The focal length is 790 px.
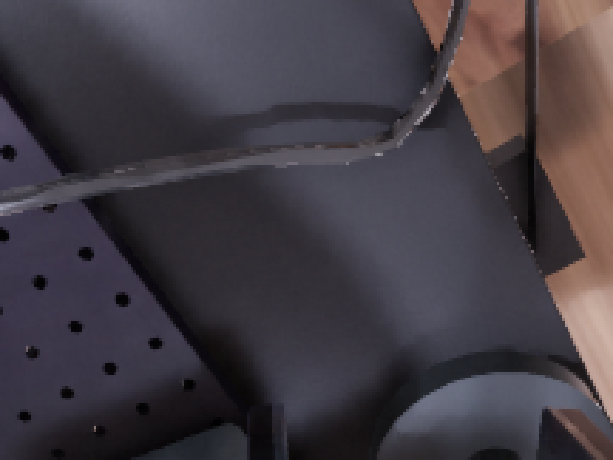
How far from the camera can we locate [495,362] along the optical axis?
0.35 metres

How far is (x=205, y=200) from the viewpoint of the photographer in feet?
1.09

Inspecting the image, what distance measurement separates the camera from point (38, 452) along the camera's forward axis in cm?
36.1

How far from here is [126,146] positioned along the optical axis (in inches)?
12.72

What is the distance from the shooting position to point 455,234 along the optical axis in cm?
34.5

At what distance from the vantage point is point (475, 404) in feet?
1.15

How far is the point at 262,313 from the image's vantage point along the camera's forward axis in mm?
354

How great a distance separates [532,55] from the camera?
441 millimetres

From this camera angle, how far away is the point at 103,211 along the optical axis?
0.33 meters
